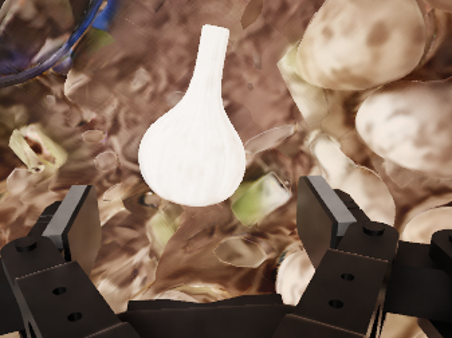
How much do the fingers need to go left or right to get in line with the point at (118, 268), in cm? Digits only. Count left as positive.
4.1
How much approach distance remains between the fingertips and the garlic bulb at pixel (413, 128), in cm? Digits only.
4.0
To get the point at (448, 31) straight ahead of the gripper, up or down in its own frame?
up
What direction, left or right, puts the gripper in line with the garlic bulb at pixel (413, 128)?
right
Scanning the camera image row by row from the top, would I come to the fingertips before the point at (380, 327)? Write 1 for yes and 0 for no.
1
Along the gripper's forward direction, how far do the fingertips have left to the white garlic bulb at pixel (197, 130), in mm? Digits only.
41
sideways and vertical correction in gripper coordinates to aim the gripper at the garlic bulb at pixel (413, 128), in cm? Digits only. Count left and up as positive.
-9.0, 1.5
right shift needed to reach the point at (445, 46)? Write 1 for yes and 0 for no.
1
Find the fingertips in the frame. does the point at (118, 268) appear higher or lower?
lower
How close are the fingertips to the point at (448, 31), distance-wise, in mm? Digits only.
130
